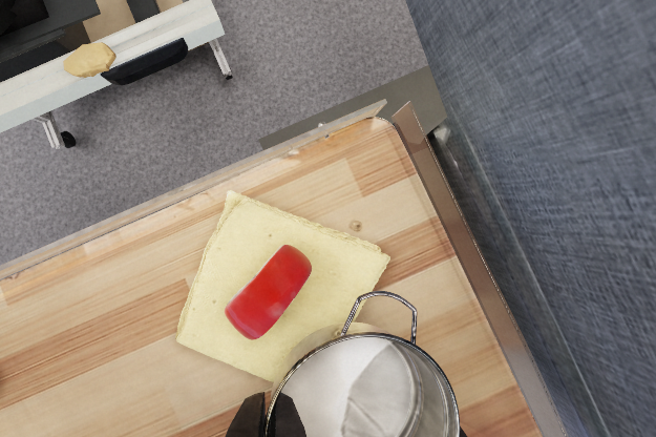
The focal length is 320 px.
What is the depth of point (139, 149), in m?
0.831
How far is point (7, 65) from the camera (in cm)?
59.3
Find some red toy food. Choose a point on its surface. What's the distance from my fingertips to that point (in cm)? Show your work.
Where the fingertips would meet: at (271, 414), depth: about 16.9 cm
Red toy food: at (263, 289), depth: about 17.9 cm
Forward = object depth - fingertip depth = 17.9 - 16.9 = 1.0 cm
Right of the fingertips: about -0.4 cm
Down from the fingertips: about -6.4 cm
Straight-line distance = sqrt(forward^2 + right^2 + down^2) = sqrt(1.0^2 + (-0.4)^2 + (-6.4)^2) = 6.5 cm
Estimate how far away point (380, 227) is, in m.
0.220
